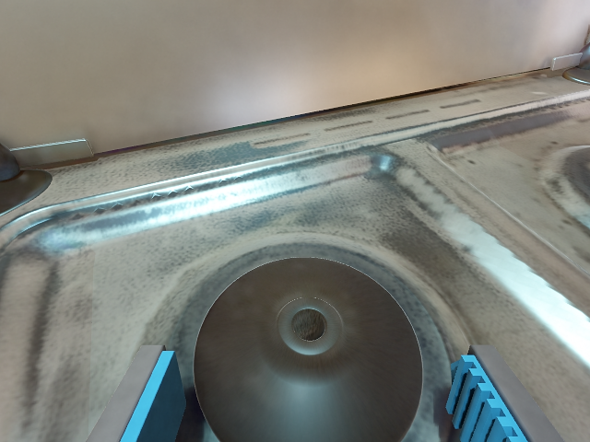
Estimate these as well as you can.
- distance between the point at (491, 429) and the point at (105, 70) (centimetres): 22.4
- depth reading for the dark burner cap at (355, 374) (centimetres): 10.1
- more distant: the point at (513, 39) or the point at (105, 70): point at (513, 39)
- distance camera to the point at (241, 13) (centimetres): 19.3
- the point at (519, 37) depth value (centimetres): 28.0
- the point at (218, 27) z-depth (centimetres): 19.2
